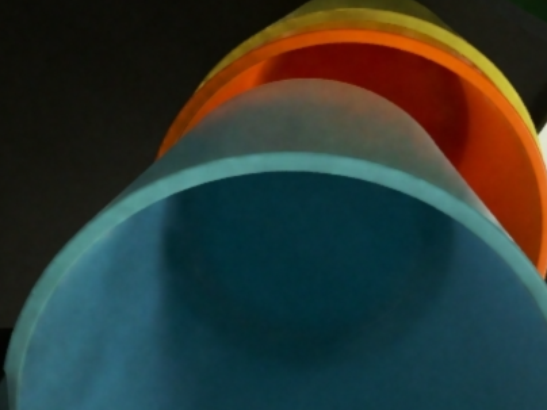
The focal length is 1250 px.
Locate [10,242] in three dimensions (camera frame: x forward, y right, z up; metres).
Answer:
(0.355, -0.073, -0.011)

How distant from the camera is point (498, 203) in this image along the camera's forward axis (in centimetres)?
26.8

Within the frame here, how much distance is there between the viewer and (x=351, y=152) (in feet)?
0.514

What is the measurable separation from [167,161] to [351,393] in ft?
0.260

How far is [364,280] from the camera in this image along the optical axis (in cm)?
24.2

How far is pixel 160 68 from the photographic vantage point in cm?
33.4

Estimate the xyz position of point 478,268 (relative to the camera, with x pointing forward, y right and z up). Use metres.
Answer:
(0.212, 0.035, -0.011)

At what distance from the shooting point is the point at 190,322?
0.780ft

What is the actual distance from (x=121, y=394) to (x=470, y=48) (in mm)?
97

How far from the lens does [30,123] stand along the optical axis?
1.123 feet

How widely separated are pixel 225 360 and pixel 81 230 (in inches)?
3.35

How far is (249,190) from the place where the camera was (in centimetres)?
23.7

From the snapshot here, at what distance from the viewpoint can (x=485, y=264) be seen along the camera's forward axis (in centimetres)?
20.4

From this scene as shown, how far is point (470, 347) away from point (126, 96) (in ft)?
0.506
